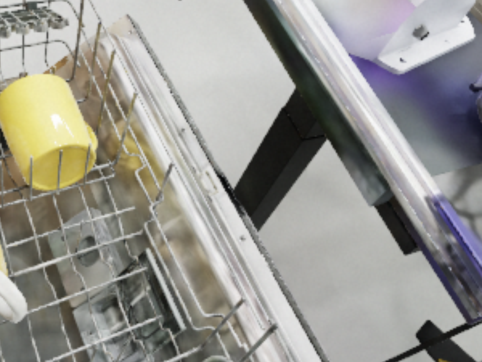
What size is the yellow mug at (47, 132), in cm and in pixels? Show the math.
Real size ≈ 12.6 cm
Opposite edges: (20, 78), (72, 183)
Size in the image = √((72 − 20)² + (183 − 78)²) = 117 px
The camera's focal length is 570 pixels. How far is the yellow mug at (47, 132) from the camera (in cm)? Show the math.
Depth = focal length × real size / size in the image = 570 × 12.6 / 117 = 61.4 cm
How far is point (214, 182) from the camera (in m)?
0.687
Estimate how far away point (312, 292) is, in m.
1.307
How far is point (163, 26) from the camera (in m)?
1.743
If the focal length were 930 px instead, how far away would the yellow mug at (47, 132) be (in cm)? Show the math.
Depth = focal length × real size / size in the image = 930 × 12.6 / 117 = 100.2 cm
